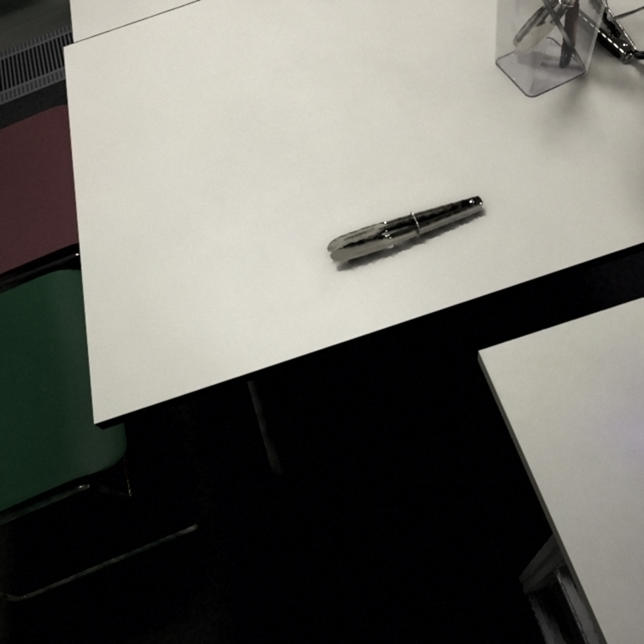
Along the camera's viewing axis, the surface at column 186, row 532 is 137.2 centimeters out.
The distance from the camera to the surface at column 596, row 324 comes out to 65.3 centimeters.
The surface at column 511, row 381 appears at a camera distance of 64.1 centimeters.
